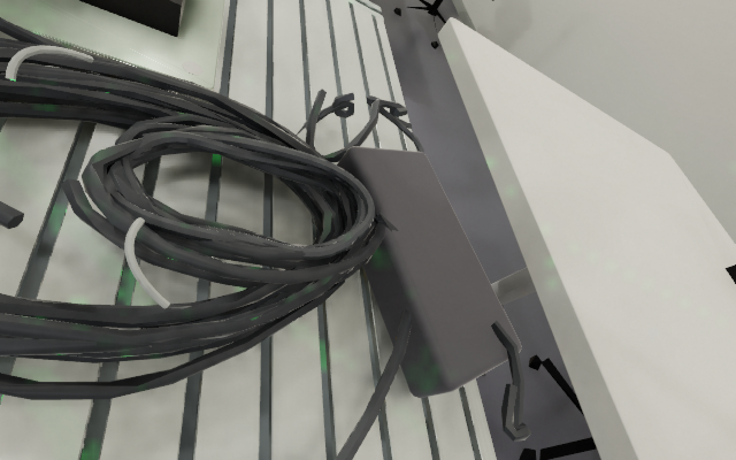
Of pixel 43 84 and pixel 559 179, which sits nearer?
pixel 43 84

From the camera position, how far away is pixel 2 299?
107 mm

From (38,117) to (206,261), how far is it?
0.349 ft

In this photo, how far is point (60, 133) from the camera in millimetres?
162

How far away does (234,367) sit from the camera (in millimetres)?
153

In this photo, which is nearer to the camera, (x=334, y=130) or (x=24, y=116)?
(x=24, y=116)

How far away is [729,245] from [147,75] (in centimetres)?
93.3

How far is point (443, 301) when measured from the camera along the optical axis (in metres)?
0.187

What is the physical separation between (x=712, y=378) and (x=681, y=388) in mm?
77

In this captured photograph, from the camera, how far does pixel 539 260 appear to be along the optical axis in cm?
28.8

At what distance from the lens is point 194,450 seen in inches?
5.21

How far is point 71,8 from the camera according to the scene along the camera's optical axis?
0.586 ft

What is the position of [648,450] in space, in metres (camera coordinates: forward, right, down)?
(0.221, 0.180, 0.141)

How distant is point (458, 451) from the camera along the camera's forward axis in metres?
0.189

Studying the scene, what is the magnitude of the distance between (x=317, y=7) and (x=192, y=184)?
25.8 cm

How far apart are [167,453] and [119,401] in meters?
0.026

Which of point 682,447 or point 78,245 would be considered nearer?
point 78,245

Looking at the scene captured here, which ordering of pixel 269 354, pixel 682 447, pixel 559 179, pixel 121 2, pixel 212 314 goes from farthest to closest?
pixel 559 179 > pixel 682 447 > pixel 121 2 > pixel 269 354 > pixel 212 314

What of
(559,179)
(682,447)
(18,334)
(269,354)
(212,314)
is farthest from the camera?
(559,179)

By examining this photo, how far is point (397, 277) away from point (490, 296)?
65mm

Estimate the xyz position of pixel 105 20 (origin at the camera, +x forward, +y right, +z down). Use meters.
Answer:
(0.186, -0.142, -0.113)

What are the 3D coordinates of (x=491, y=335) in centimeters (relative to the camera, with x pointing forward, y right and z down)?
(19.4, 7.0, 5.9)

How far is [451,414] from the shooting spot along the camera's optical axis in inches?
7.80
